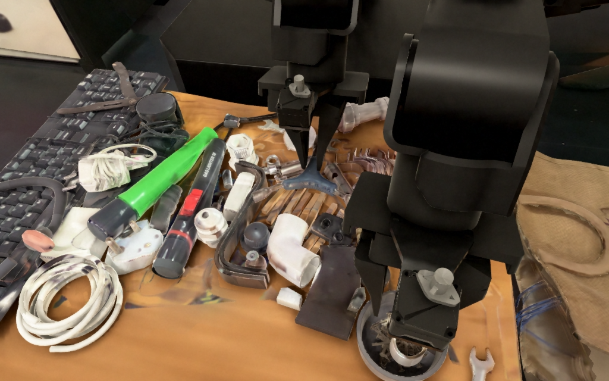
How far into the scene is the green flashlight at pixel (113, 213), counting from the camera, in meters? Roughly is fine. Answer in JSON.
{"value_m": 0.40}

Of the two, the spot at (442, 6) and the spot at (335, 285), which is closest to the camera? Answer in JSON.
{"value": "spot at (442, 6)"}

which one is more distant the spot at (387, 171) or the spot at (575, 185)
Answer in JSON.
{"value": "spot at (575, 185)"}

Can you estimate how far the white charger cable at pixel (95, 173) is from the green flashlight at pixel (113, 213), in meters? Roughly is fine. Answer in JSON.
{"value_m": 0.06}

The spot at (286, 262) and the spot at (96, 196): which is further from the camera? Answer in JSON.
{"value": "spot at (96, 196)"}

